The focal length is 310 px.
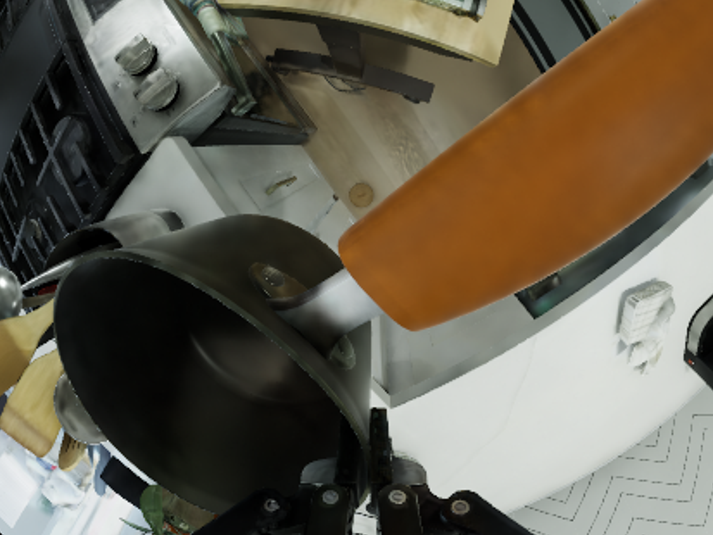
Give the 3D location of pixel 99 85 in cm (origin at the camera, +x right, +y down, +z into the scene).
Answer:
(-36.5, -25.5, 27.9)

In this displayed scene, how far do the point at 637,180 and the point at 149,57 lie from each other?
454mm

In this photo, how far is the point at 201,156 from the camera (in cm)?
39.7

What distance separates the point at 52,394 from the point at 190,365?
160 mm

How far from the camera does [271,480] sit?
6.33 inches

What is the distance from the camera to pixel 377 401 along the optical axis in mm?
447

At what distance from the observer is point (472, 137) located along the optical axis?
40 millimetres

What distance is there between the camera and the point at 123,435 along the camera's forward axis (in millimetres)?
136

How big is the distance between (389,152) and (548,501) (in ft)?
4.311

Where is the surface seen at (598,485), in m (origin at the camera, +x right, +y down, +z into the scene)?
(0.646, 0.592, 0.508)

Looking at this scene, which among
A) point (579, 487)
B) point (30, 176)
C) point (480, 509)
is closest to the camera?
point (480, 509)

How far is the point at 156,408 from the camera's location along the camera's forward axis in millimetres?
167

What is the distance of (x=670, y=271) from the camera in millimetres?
336

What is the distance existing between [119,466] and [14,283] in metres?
1.074

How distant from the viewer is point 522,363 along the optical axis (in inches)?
16.12

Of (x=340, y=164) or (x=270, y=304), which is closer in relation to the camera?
(x=270, y=304)

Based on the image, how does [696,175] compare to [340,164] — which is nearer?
[696,175]
